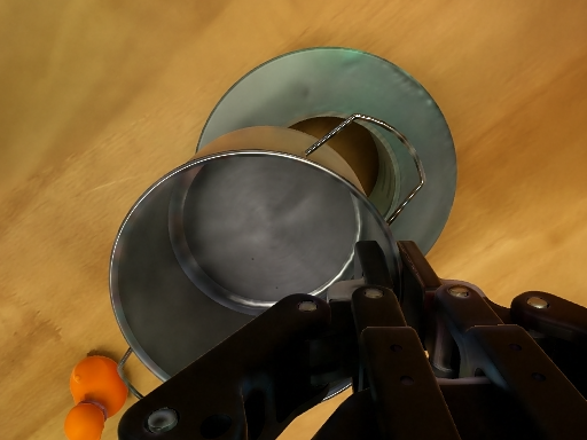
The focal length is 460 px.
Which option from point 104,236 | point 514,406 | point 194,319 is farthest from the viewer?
point 104,236

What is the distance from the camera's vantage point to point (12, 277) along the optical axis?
0.31 metres

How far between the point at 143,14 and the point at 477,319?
0.787 feet

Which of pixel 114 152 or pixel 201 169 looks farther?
pixel 114 152

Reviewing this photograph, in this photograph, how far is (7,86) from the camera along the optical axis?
270 millimetres

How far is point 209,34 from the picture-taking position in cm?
26.2

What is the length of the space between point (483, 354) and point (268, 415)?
49 mm

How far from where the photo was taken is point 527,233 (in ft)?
1.00

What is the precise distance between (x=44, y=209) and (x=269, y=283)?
0.17 metres

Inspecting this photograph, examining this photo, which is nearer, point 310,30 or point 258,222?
point 258,222

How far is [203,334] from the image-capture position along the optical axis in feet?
0.63

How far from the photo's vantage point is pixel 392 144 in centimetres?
23.7

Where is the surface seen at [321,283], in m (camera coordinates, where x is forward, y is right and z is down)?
(0.220, 0.013, 0.030)

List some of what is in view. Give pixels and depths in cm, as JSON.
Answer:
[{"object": "orange toy", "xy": [103, 380], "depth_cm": 31.6}]

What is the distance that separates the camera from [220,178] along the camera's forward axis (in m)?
0.20

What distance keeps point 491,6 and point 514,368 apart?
0.778ft

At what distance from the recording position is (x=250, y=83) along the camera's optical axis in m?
0.23

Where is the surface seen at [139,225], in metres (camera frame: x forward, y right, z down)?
(0.158, -0.053, 0.002)
